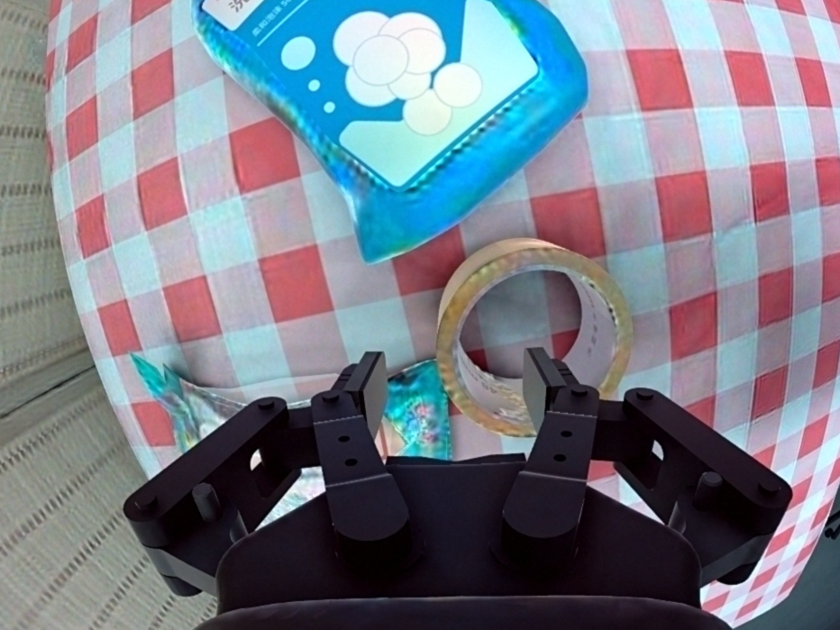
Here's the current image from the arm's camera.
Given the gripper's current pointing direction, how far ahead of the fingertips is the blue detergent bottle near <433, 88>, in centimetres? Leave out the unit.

3.4

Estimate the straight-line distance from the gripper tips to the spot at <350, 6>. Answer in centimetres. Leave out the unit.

17.0

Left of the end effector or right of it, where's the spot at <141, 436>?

left

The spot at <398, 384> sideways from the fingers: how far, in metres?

left by 0.031

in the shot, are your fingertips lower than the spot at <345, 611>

no

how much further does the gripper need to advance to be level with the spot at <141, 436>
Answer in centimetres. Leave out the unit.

7.6

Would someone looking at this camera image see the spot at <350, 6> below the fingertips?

no

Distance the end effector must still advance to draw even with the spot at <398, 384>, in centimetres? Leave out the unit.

6.4

